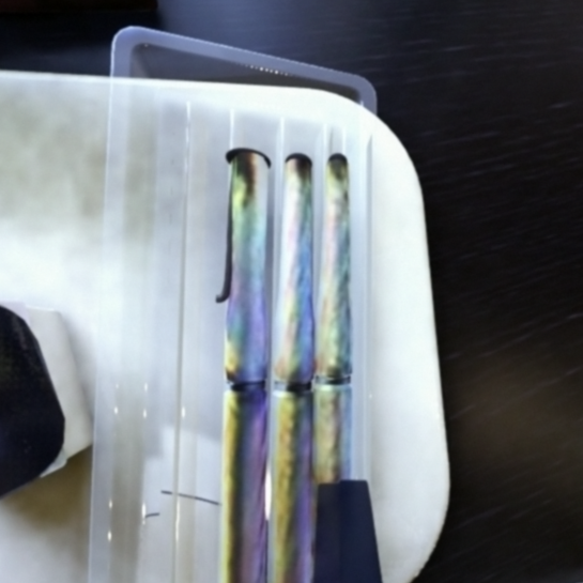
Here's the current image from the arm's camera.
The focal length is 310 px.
**How far is it, along the gripper's heading, from the fingertips to the slender multicoloured cylinder at (298, 351)? I need it in millimeters. Tell me briefly.**
The slender multicoloured cylinder at (298, 351): 11 mm.

**Check: the slender multicoloured cylinder at (298, 351) lies to the left of the end effector?**
Yes

**What's the remaining forward stroke to the spot at pixel (46, 149)? I need it in millimeters. Tell me briefly.**
26 mm along the approach axis.

**Is the spot at pixel (40, 190) to the gripper's left or to its right? Tell me briefly.**
Left!

**In this wrist-cam shot, is the spot at pixel (46, 149) on the left or the right side of the fingers? Tell me briefly.**
Left.

